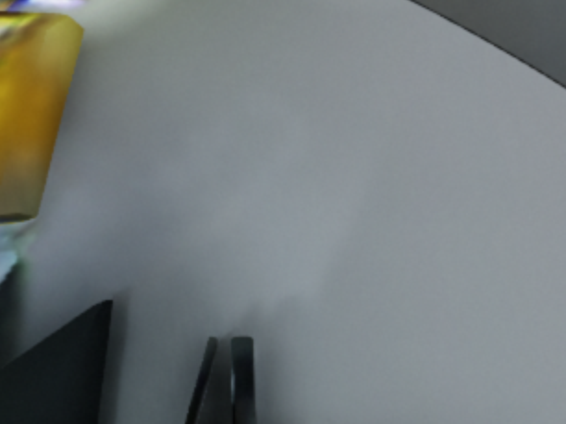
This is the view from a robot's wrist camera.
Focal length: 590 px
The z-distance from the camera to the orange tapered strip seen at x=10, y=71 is 144 mm.
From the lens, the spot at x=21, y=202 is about 129 mm away.
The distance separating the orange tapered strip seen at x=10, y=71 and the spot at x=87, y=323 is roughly 74 mm.
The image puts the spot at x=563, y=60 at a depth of 1290 mm.
